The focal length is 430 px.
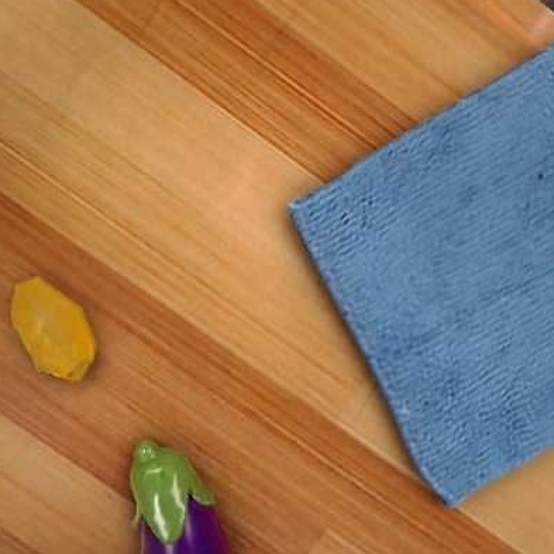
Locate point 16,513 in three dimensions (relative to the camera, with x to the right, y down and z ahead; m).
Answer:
(-0.087, 0.079, 0.133)

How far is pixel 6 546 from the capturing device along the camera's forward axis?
0.437ft

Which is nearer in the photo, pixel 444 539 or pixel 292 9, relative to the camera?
pixel 292 9

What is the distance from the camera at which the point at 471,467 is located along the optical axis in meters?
0.15

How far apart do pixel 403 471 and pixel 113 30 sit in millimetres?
167

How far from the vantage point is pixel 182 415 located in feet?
0.45

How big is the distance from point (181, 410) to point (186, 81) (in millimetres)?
104

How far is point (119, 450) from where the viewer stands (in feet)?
0.45

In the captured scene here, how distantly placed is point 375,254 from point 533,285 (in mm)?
48

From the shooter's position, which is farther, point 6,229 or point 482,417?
point 482,417

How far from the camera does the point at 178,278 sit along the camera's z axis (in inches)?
5.29

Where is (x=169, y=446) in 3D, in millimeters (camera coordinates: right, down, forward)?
(-36, 56, 139)

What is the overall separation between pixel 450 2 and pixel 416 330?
9.9 centimetres

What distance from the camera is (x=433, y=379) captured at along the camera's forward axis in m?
0.14

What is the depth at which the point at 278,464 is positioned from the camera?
14.5 cm

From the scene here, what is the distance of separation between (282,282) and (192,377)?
1.65 inches

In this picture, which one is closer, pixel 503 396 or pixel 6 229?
pixel 6 229

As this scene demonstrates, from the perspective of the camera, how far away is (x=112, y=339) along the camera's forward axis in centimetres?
13.3

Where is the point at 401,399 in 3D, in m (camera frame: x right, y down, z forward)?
(0.037, 0.038, 0.142)

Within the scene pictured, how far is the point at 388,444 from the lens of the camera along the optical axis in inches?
5.89

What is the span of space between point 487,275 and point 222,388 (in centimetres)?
8.8
